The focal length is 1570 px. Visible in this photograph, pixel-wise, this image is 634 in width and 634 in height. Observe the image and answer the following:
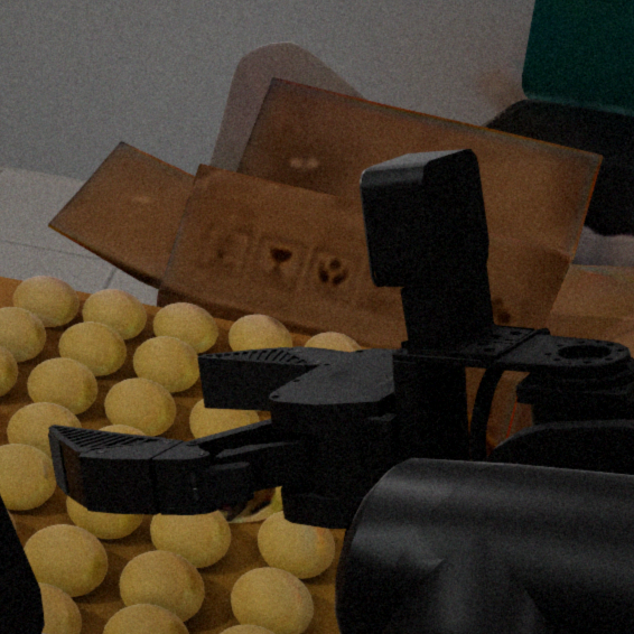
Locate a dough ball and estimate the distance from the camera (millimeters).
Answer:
(70, 390), 1079 millimeters

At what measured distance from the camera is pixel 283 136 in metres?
1.490

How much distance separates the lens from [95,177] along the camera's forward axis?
141.3cm

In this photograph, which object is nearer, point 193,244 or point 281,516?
point 281,516

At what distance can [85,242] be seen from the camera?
52.14 inches

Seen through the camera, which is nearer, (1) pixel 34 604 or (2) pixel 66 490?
(1) pixel 34 604

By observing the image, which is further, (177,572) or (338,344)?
(338,344)

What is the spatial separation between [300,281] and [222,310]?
0.233ft

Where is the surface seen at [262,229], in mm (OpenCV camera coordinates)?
(-45, -72, 1289)

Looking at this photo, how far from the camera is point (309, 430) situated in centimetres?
63.7

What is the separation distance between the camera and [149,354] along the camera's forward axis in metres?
1.129

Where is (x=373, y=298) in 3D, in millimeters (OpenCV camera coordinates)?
(46, -15, 1272)

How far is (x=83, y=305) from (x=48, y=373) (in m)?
0.150

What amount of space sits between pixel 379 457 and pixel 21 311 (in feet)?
1.881

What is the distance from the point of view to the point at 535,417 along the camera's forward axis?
0.596m

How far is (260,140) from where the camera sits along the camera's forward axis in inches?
58.67

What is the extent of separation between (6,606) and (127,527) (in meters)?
0.689

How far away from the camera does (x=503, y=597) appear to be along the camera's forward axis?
49.0 cm
